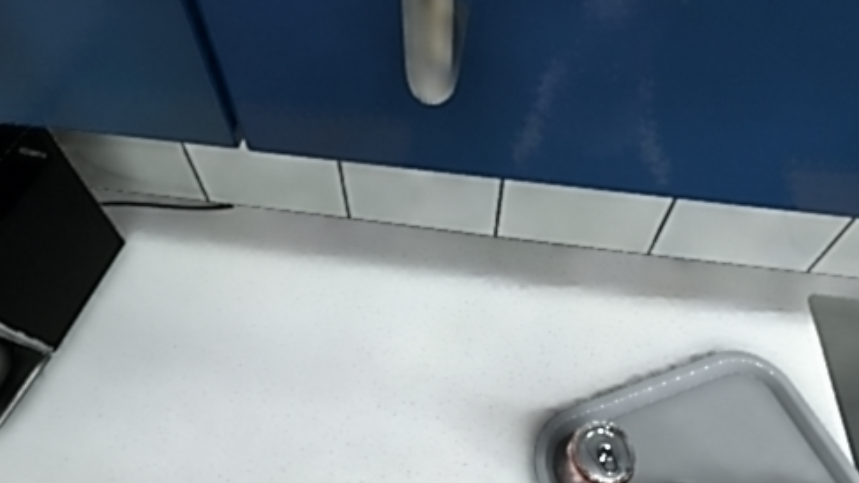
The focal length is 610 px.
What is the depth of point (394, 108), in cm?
13.8
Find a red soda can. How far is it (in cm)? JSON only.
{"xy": [588, 480], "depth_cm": 53.3}
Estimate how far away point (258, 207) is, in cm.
85.1
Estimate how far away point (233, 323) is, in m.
0.74
